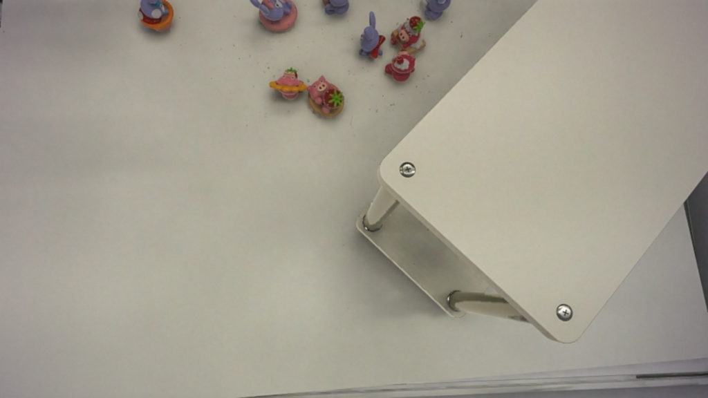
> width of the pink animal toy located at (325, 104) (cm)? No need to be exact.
Approx. 6cm
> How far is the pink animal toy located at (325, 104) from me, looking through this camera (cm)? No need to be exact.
Approx. 68cm
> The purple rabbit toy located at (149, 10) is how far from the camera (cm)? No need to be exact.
Approx. 68cm
